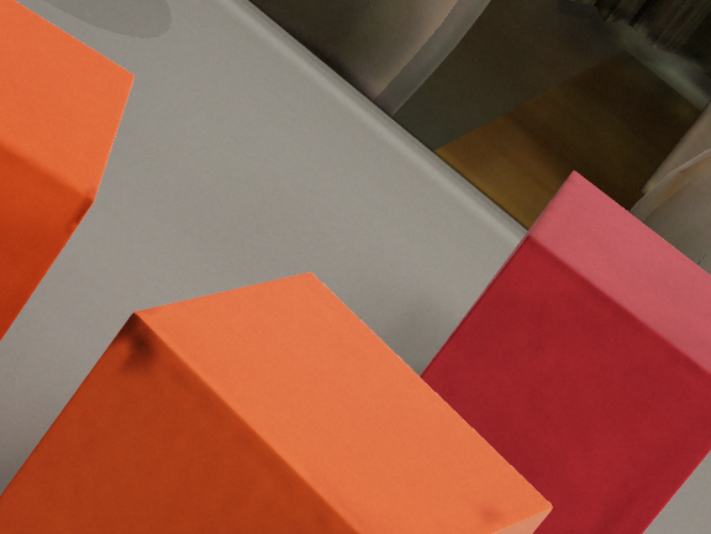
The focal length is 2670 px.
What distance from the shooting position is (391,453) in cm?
42.5

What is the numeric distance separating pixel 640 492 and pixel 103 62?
0.509ft

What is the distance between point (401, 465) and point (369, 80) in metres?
0.387

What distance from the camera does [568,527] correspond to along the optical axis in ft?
1.850

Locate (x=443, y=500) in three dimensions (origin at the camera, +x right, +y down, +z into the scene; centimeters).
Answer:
(1.4, 3.7, 42.3)

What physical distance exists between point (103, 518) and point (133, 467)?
1.0 cm

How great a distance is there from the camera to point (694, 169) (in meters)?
0.797

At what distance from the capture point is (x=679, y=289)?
1.898ft

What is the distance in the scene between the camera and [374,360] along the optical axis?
17.70 inches

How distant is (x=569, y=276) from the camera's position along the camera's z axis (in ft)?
1.798

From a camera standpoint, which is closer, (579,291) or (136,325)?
(136,325)

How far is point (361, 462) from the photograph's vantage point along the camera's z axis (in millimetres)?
416

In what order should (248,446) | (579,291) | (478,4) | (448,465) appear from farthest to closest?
(478,4) > (579,291) > (448,465) > (248,446)

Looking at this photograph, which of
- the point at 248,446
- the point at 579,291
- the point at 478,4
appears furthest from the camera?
the point at 478,4

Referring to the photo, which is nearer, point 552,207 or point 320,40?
point 552,207

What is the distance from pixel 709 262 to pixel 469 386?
0.248 m

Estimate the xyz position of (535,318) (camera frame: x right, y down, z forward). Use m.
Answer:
(0.037, 0.011, 0.552)

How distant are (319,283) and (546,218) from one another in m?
0.113

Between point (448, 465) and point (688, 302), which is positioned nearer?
point (448, 465)

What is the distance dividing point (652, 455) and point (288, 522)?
16.9cm

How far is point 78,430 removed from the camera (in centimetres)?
41.8

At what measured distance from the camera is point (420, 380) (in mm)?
454

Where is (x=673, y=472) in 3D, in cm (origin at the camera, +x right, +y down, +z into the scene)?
(6.6, 4.3, 55.5)
